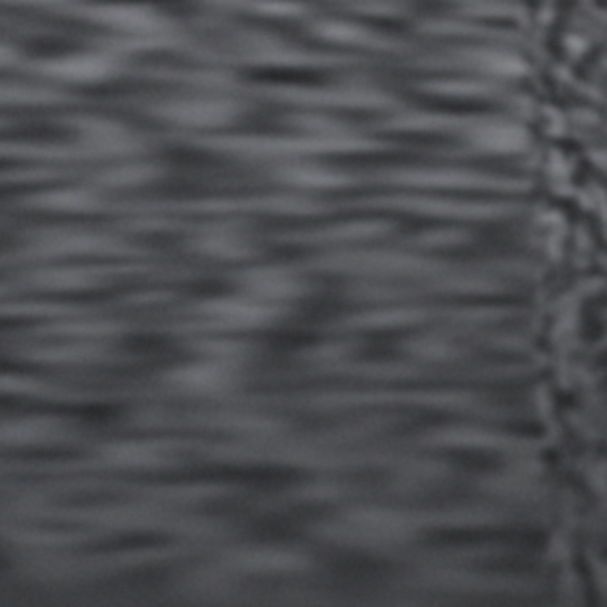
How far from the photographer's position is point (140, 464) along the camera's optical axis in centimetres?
9.3

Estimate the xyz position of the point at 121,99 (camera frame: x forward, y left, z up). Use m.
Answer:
(0.111, 0.015, 0.017)

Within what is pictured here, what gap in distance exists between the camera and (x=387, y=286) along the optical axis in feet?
0.340

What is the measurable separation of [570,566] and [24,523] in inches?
1.51

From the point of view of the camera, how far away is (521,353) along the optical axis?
0.101 m

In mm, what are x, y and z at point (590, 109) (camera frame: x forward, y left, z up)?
(115, -24, 16)

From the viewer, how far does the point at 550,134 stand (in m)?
0.114

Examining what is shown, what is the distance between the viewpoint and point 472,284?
105 millimetres

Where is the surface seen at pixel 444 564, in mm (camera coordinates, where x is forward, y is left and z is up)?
(91, -10, -18)

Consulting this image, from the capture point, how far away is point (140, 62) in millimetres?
114

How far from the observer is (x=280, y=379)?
0.098m

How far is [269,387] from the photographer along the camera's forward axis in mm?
98

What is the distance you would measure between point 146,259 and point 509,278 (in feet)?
0.093

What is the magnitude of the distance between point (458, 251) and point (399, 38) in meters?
0.023

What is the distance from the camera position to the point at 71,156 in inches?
4.24
